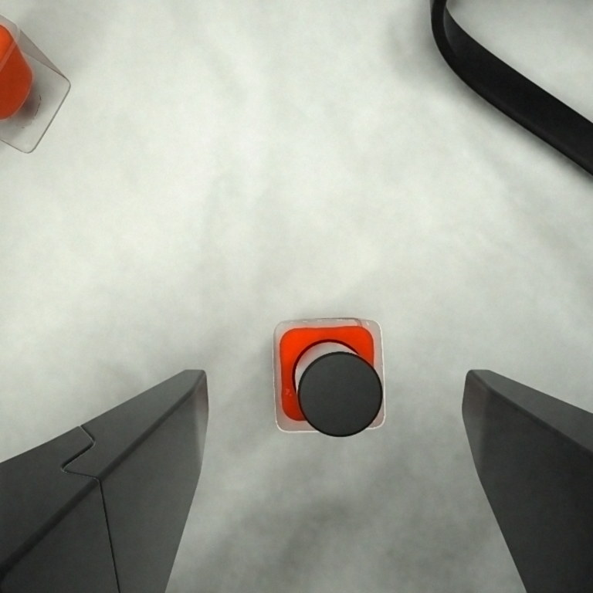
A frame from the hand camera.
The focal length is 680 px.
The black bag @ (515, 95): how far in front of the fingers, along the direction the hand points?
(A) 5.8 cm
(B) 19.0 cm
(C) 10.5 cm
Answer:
(C) 10.5 cm
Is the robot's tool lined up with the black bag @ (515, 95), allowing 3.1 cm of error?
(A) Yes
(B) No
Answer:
(B) No
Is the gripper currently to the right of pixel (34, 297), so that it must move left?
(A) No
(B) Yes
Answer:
(B) Yes
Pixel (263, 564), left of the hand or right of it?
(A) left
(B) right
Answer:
(A) left
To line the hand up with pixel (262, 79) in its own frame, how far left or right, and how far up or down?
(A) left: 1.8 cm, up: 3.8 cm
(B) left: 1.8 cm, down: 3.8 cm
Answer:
(A) left: 1.8 cm, up: 3.8 cm
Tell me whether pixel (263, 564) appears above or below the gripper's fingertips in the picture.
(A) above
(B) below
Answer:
(B) below
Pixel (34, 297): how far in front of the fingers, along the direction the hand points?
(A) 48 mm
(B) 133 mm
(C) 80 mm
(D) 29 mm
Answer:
(C) 80 mm
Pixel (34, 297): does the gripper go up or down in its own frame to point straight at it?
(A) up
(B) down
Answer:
(B) down
